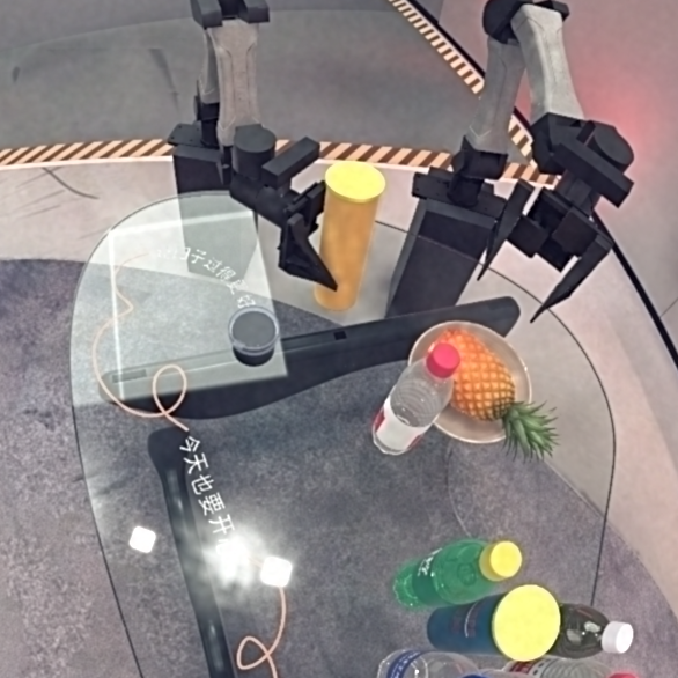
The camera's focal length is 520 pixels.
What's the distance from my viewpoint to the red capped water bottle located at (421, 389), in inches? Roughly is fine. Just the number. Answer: 21
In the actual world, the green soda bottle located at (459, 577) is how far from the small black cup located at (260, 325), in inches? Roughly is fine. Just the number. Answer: 16
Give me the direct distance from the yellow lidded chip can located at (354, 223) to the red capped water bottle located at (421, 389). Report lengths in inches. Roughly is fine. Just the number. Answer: 8
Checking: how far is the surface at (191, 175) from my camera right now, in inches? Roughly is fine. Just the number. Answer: 38
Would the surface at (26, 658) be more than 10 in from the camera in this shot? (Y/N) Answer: Y.
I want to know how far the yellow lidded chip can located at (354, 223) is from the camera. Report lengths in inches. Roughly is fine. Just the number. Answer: 24
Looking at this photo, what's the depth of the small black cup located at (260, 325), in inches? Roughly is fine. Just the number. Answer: 27
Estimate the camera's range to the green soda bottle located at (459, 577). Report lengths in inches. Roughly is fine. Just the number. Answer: 17
